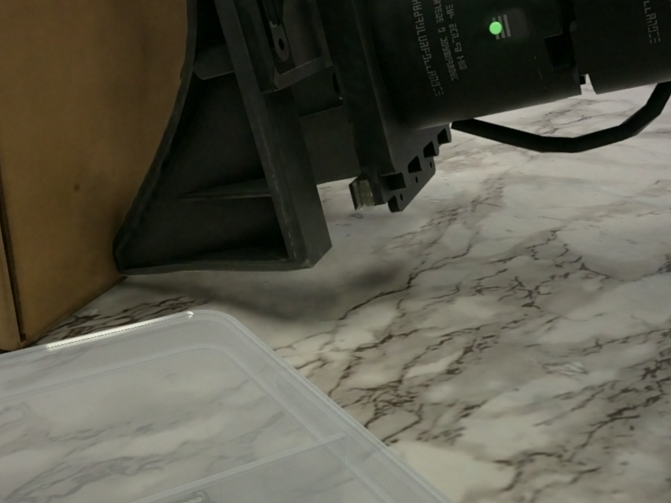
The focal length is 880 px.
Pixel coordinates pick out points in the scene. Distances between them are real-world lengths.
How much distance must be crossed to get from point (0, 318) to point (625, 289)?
20.2 centimetres

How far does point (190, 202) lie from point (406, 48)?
83 mm

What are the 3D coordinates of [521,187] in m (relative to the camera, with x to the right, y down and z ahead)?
(0.088, -0.030, 0.415)

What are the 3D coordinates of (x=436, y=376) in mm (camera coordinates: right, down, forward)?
(28, 35, 245)

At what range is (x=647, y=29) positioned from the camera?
0.780 ft

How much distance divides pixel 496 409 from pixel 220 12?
12.7 centimetres

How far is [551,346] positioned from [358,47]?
0.105 m

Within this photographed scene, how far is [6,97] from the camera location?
0.779 ft

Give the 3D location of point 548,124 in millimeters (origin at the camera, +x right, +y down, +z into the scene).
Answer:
(130, -78, 539)

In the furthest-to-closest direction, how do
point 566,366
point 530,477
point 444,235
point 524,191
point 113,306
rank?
1. point 524,191
2. point 444,235
3. point 113,306
4. point 566,366
5. point 530,477

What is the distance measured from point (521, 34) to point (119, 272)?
15.2 centimetres

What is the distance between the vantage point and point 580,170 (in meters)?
0.443

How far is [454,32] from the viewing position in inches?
10.01

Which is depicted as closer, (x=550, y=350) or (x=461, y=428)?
(x=461, y=428)

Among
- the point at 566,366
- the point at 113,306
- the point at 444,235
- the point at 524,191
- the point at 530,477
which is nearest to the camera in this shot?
the point at 530,477

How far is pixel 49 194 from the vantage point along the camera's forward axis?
26.0 centimetres

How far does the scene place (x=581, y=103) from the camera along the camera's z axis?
600mm

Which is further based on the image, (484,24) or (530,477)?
(484,24)

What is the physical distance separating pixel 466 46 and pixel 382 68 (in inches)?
1.03

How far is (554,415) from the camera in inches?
8.89

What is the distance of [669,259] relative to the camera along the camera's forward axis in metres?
0.328

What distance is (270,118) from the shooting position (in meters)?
0.240

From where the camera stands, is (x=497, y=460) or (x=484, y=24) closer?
(x=497, y=460)
